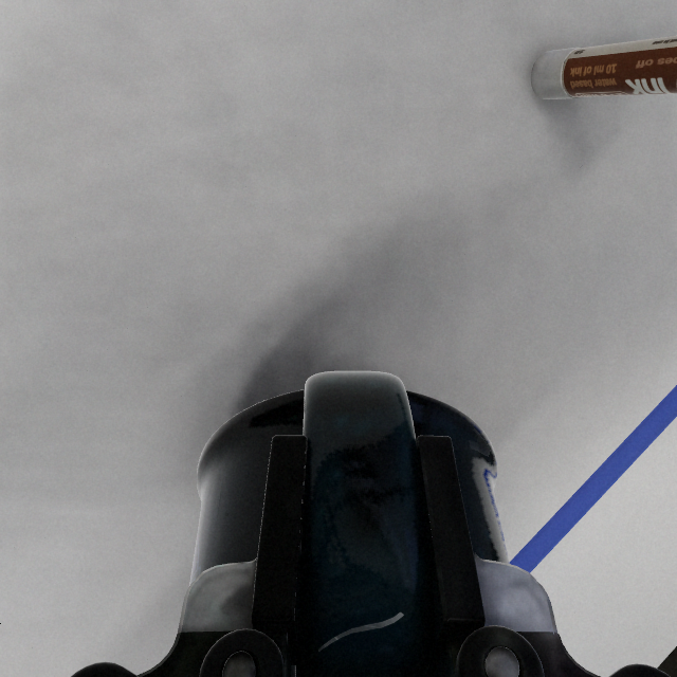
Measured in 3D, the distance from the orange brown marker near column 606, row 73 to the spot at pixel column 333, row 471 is 17.4 cm.
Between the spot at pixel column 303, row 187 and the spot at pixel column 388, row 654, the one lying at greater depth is the spot at pixel column 303, row 187.
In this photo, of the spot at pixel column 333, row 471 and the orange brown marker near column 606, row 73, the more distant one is the orange brown marker near column 606, row 73.
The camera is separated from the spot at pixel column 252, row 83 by 18.3 cm.
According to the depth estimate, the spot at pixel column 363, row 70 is 19.7 cm from the camera.
